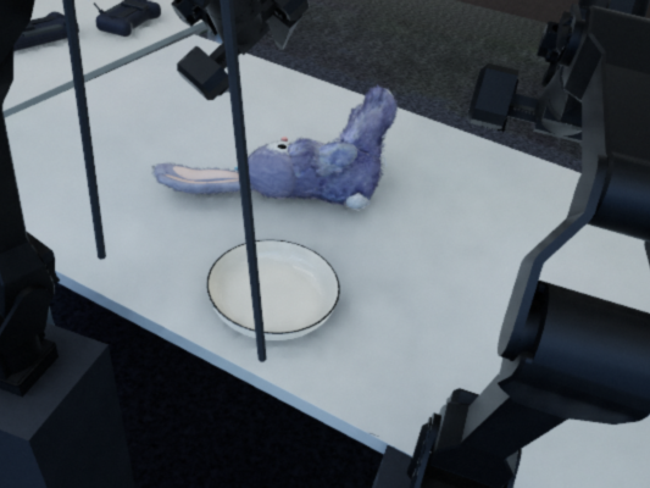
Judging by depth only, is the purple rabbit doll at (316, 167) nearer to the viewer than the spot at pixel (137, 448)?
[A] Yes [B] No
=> A
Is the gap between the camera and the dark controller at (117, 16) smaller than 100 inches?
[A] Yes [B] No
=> A
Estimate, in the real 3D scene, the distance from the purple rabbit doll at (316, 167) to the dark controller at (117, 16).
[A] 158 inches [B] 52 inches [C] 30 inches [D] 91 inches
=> C
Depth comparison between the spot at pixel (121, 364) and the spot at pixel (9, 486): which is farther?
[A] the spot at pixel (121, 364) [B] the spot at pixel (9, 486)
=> A
